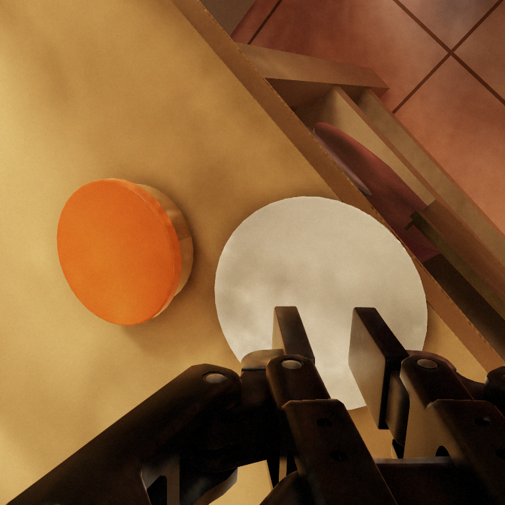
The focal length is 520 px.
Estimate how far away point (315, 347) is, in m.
0.255
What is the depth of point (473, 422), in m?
0.094
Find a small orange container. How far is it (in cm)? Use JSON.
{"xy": [129, 256], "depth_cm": 26.6}
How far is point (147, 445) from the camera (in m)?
0.091
